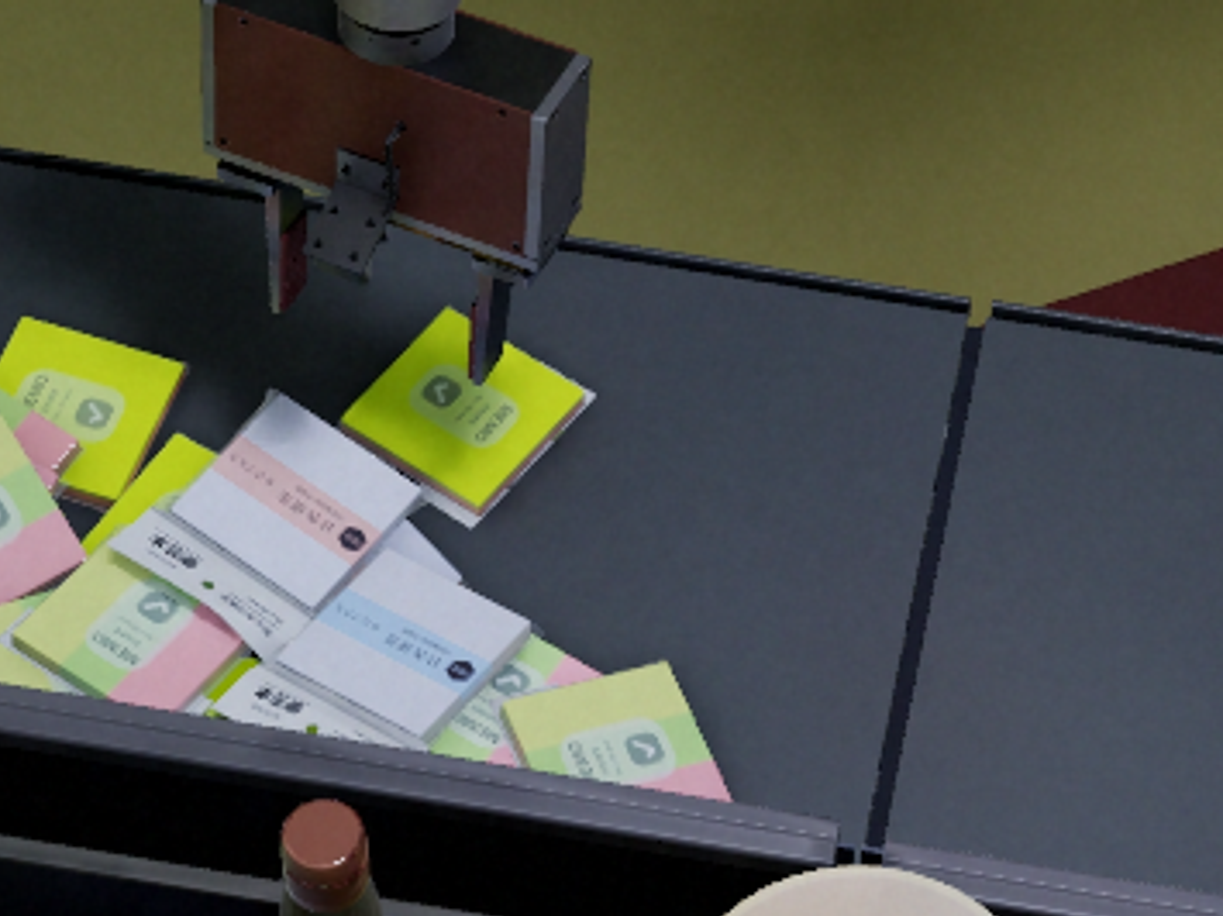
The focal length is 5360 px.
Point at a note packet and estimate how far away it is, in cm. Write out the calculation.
Position in the image: (270, 545)
Edges: (210, 461), (340, 591)
Size in pixels = sqrt((340 - 210)^2 + (591 - 461)^2) = 184 px
Real size: about 8.3 cm
Distance = focal length * real size / size in pixels = 5360 * 8.3 / 184 = 241.8 cm
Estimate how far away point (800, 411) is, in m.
2.382
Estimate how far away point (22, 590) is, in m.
2.283
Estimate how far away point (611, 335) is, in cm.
240.1
